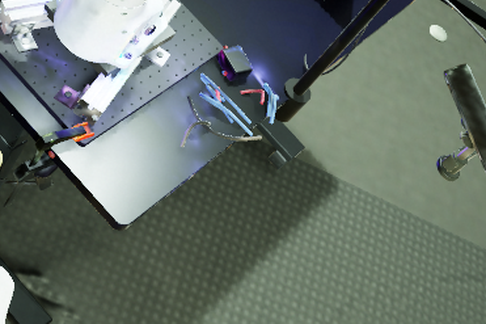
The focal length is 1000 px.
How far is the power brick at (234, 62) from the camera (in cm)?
194.1
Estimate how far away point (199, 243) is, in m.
2.633
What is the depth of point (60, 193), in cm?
252.1
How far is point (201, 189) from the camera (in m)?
2.733
